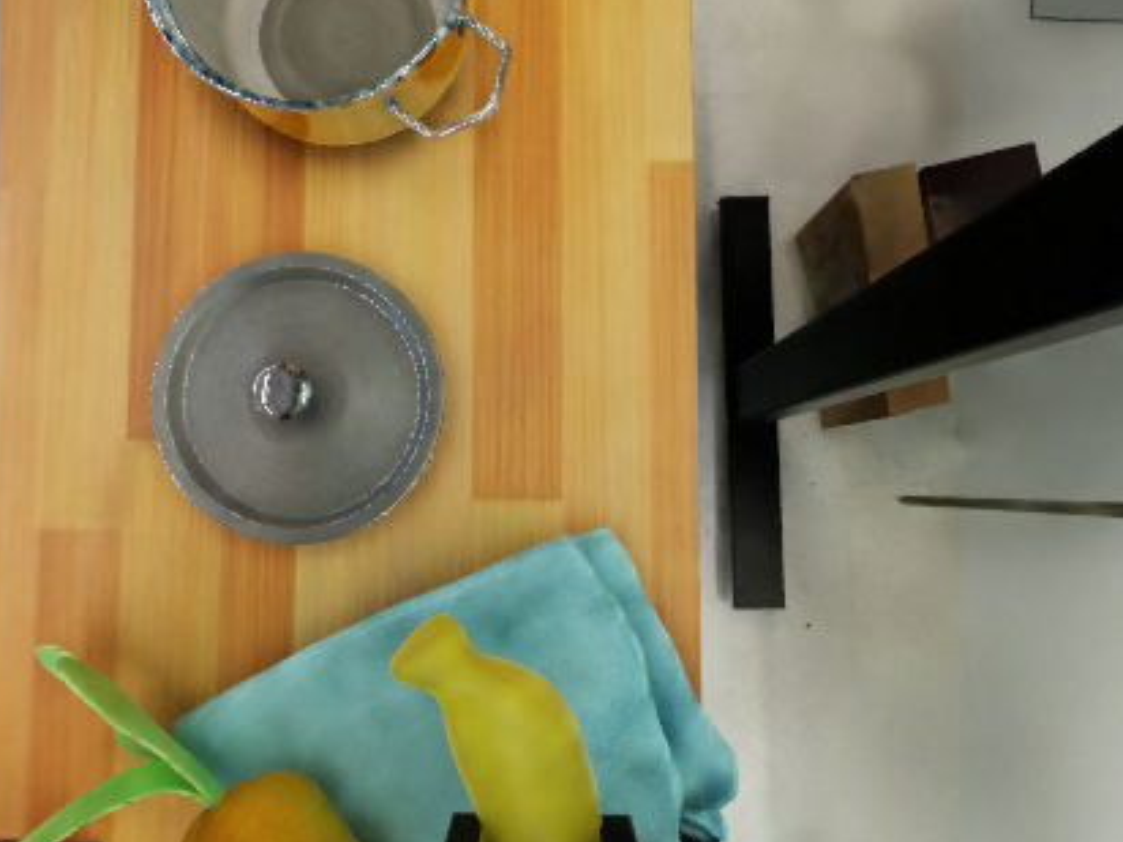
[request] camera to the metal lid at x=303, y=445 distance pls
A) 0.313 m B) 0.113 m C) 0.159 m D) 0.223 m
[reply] C
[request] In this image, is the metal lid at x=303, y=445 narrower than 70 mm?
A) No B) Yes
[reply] A
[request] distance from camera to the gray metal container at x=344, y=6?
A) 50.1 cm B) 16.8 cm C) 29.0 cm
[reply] B
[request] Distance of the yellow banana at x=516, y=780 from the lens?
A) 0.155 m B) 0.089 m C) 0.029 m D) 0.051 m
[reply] B
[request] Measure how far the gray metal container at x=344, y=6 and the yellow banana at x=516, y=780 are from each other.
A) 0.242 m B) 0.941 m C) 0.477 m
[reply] A
